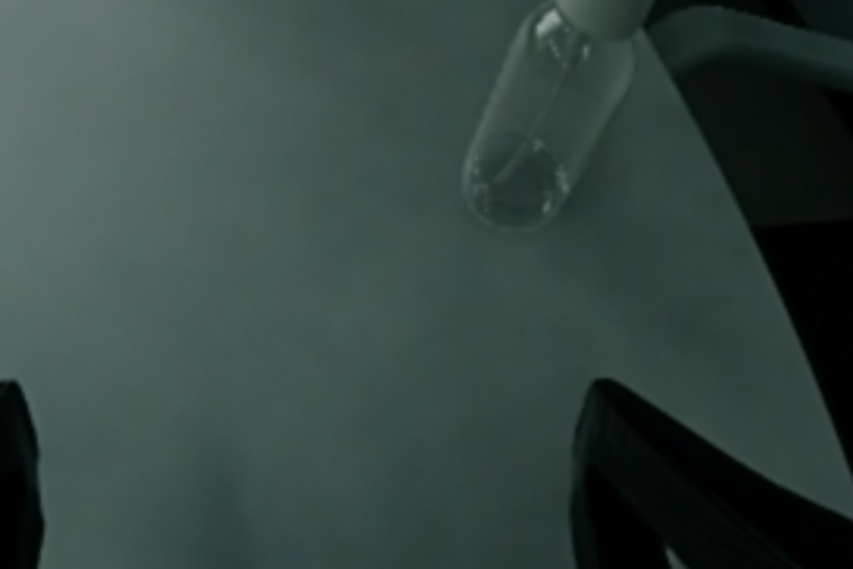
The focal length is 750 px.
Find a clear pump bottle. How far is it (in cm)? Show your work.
Pixel: (554, 76)
Edge pixels: (522, 25), (634, 81)
Span in the image = √((634 − 522)² + (81 − 25)²) = 125 px
Actual span ≈ 3.1 cm
Distance from the camera = focal length × actual span ÷ span in the image = 750 × 3.1 ÷ 125 = 18.6 cm
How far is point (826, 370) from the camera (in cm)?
50.7
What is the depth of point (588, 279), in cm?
21.8
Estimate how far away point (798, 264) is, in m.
0.566
